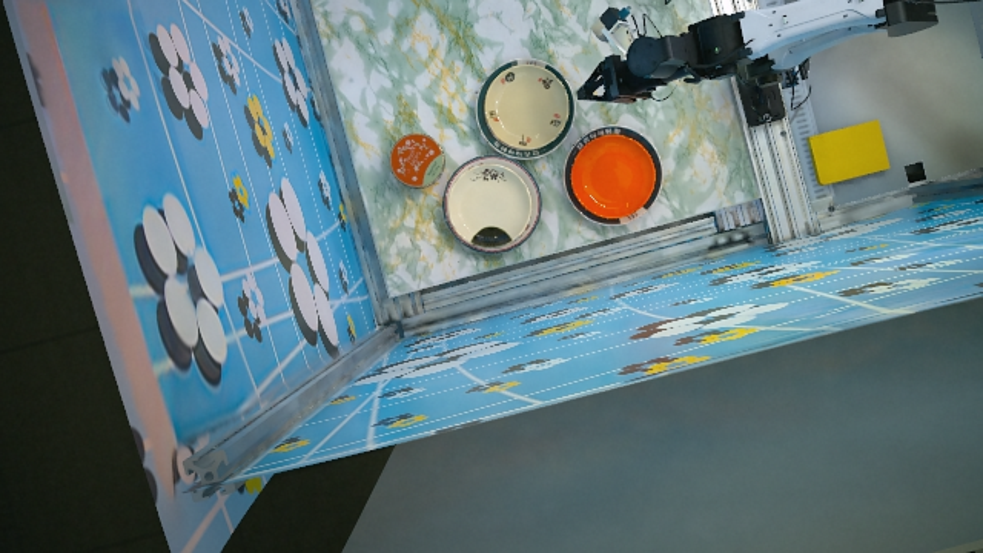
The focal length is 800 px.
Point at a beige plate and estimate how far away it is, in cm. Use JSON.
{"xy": [524, 115], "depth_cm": 145.4}
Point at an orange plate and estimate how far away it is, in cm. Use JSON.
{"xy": [599, 188], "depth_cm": 145.7}
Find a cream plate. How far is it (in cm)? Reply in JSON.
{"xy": [478, 214], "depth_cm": 145.8}
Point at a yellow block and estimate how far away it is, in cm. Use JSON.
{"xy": [865, 143], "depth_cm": 145.1}
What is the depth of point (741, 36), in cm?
113.4
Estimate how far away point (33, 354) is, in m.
2.234
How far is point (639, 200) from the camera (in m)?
1.450
